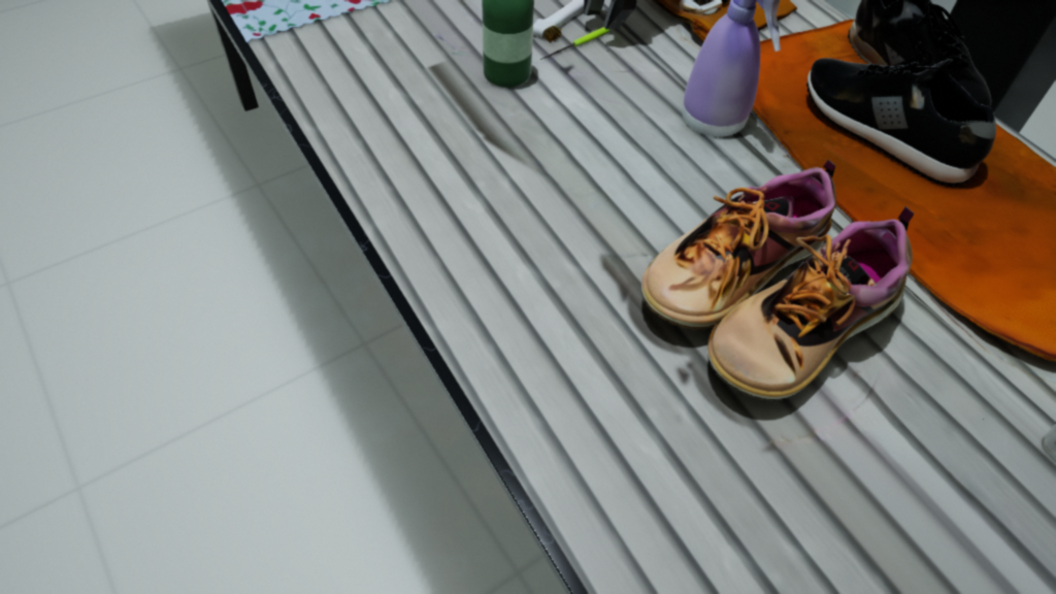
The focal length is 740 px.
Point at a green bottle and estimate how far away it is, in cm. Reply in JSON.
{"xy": [509, 43], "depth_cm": 91.8}
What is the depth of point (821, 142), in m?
0.919
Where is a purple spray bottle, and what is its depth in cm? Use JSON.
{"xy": [726, 45], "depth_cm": 84.0}
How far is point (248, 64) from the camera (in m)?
1.005
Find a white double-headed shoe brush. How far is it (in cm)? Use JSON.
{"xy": [551, 25], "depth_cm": 103.8}
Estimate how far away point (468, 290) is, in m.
0.760
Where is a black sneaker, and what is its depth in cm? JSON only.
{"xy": [913, 133], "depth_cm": 86.2}
